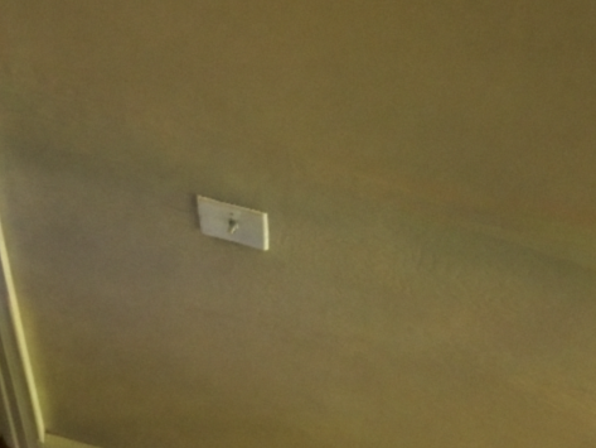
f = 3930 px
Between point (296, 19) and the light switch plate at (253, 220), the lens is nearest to point (296, 19).
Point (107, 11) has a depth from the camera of 393 cm.
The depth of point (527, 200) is 412 cm.
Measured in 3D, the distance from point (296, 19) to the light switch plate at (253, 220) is 64 cm.
